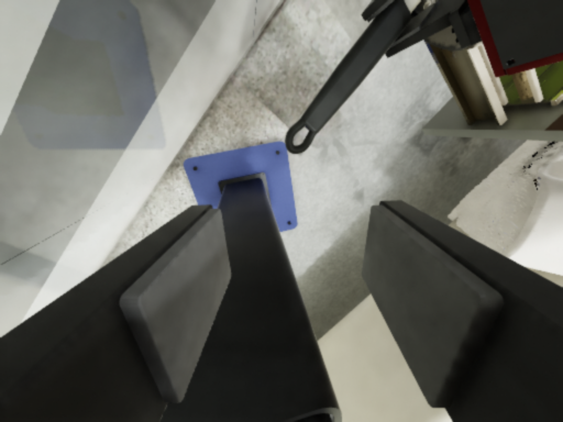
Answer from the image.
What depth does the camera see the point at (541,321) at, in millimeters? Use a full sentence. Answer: From where the picture was taken, the point at (541,321) is about 22mm away.
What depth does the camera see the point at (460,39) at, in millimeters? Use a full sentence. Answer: From where the picture was taken, the point at (460,39) is about 143mm away.
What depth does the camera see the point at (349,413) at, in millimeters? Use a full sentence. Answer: From where the picture was taken, the point at (349,413) is about 632mm away.
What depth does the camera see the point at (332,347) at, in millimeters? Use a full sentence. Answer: From where the picture was taken, the point at (332,347) is about 796mm away.
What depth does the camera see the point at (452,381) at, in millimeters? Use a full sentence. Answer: From where the picture was taken, the point at (452,381) is about 32mm away.
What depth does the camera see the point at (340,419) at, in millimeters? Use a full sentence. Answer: From where the picture was taken, the point at (340,419) is about 161mm away.
